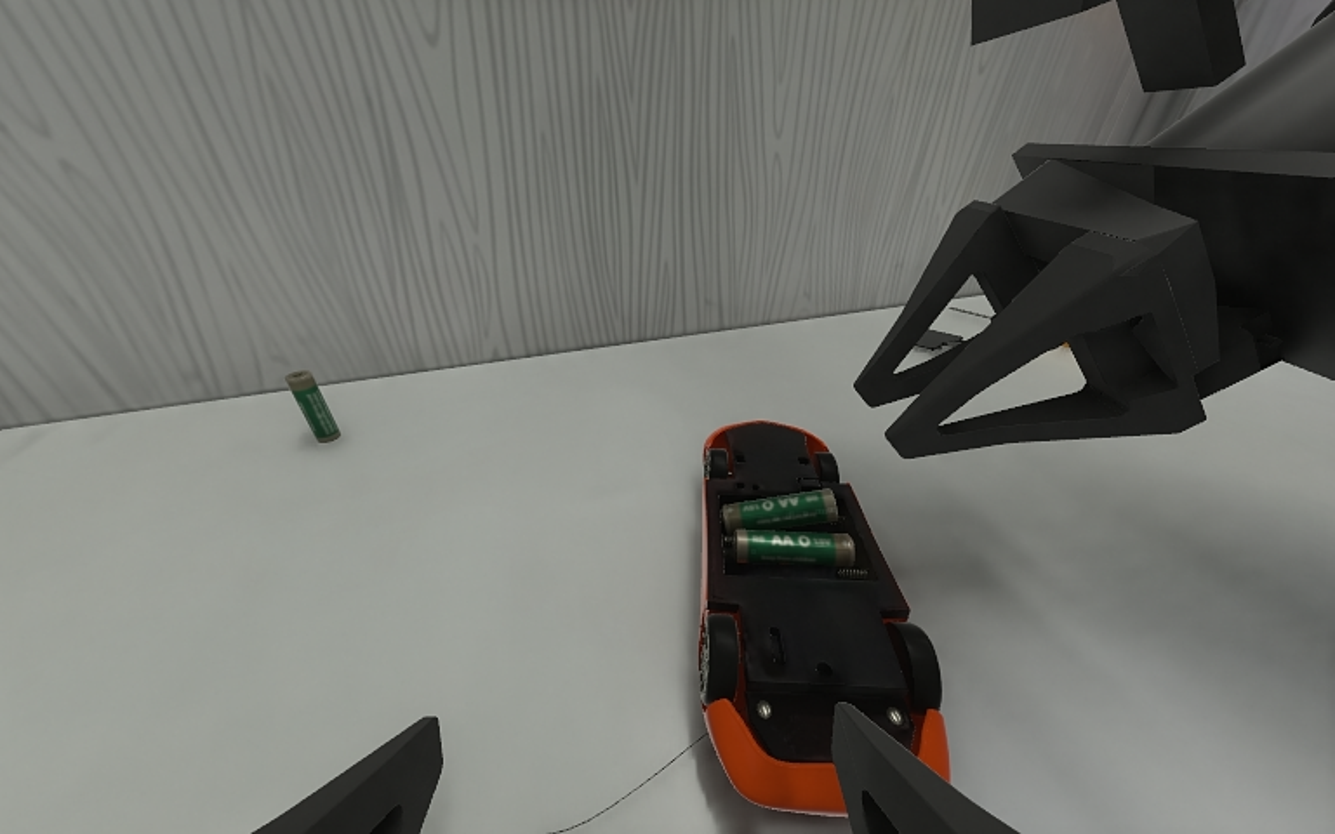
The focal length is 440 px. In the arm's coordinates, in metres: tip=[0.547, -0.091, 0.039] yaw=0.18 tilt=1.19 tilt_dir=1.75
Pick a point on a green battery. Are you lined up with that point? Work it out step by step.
Green battery: at (765, 546)
Where the gripper would land, going straight down: (644, 827)
Error right in the image ≈ 0.048 m
Error up in the image ≈ 0.080 m
Image right, in the arm's axes = (cos(yaw), sin(yaw)) = (cos(0.18), sin(0.18)) = (0.984, 0.179)
Image up, in the arm's axes = (-sin(yaw), cos(yaw)) = (-0.179, 0.984)
Move = error right * image right + error up * image up = 0.048 * (0.984, 0.179) + 0.080 * (-0.179, 0.984) = (0.033, 0.087) m
New position = tip + move = (0.547, -0.091) + (0.033, 0.087) = (0.580, -0.004) m
Length of the move = sqrt(0.033^2 + 0.087^2) = 0.093 m
Lined up (within 0.02 m)? 0.093 >= 0.02, so no
